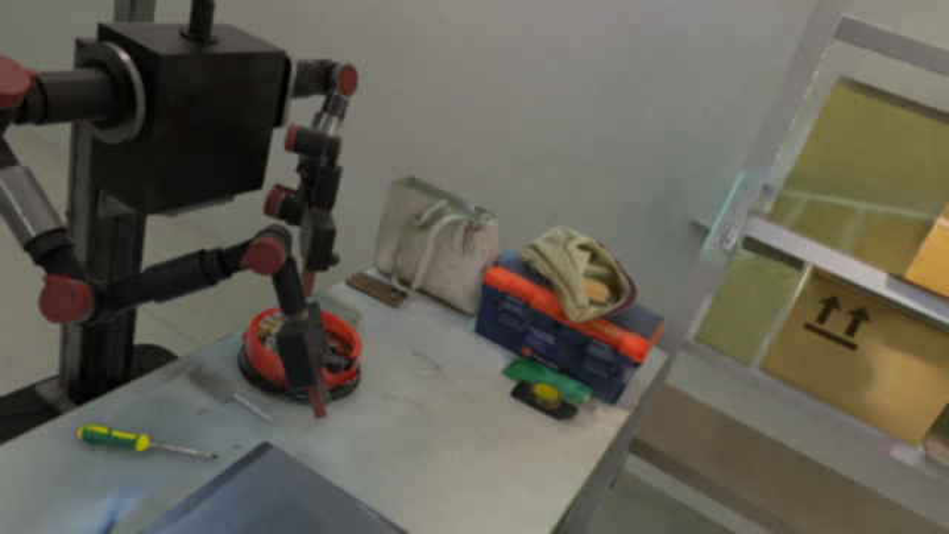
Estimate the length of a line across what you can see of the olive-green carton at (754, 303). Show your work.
Actual span ≈ 15.6 cm
Edge pixels: (719, 285), (778, 315)
Span in the image = √((778 - 719)² + (315 - 285)²) = 66 px
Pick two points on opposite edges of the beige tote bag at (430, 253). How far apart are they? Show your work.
Actual span ≈ 25.1 cm
Edge pixels: (417, 290), (453, 194)
Span in the image = √((453 - 417)² + (290 - 194)²) = 103 px
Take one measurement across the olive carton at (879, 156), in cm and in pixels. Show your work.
Actual span ≈ 39.0 cm
Edge pixels: (840, 249), (905, 98)
Span in the image = √((905 - 840)² + (249 - 98)²) = 164 px
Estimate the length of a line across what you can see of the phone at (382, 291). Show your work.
Actual span ≈ 15.5 cm
Edge pixels: (350, 275), (404, 303)
Span in the image = √((404 - 350)² + (303 - 275)²) = 61 px
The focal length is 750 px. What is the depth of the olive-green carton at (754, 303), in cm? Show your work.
Depth = focal length × actual span / span in the image = 750 × 15.6 / 66 = 177.3 cm
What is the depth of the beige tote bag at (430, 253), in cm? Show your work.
Depth = focal length × actual span / span in the image = 750 × 25.1 / 103 = 182.8 cm
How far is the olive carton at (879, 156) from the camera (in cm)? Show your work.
Depth = focal length × actual span / span in the image = 750 × 39.0 / 164 = 178.4 cm
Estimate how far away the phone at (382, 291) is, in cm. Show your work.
Depth = focal length × actual span / span in the image = 750 × 15.5 / 61 = 190.6 cm
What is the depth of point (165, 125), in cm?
129.6
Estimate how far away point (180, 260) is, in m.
1.124
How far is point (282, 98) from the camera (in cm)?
153.3
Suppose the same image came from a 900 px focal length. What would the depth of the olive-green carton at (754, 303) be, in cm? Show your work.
Depth = focal length × actual span / span in the image = 900 × 15.6 / 66 = 212.7 cm
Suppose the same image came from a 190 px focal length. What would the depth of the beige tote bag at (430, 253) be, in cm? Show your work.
Depth = focal length × actual span / span in the image = 190 × 25.1 / 103 = 46.3 cm
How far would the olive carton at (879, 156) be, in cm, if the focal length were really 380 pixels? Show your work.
Depth = focal length × actual span / span in the image = 380 × 39.0 / 164 = 90.4 cm
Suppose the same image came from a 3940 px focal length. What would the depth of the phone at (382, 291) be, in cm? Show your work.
Depth = focal length × actual span / span in the image = 3940 × 15.5 / 61 = 1001.1 cm
